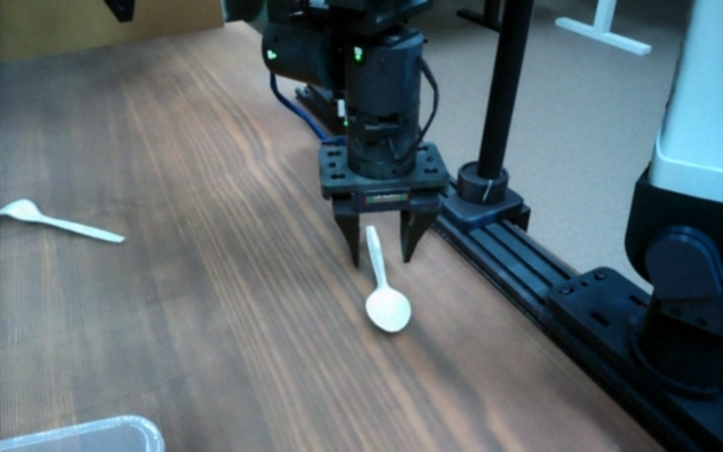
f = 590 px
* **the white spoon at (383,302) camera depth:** 51cm
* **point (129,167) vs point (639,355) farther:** point (129,167)
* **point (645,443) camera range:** 40cm
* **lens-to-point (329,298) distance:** 52cm
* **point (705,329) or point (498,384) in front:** point (705,329)
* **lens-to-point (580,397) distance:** 43cm
